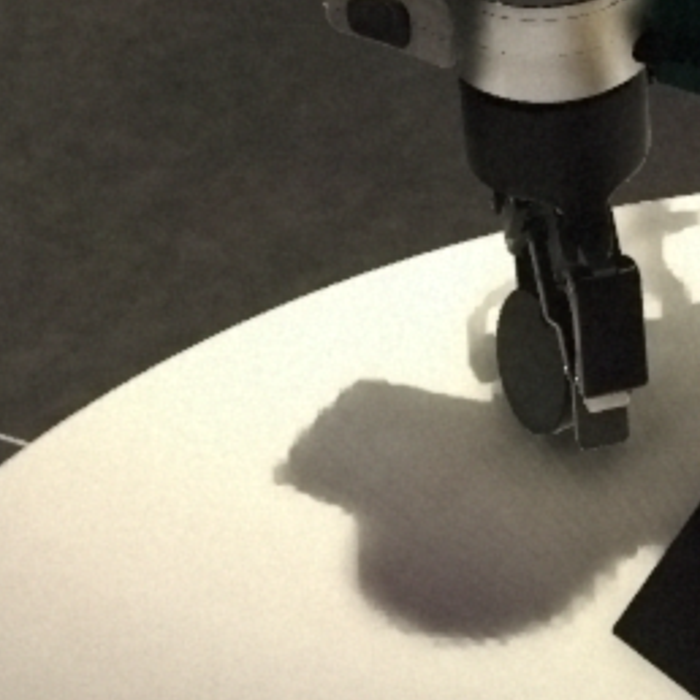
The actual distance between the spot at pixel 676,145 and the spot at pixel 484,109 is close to 6.9ft.
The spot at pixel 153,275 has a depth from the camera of 15.3ft.
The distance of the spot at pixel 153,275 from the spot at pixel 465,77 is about 6.7ft.
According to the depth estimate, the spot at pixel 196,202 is 15.5ft from the camera.
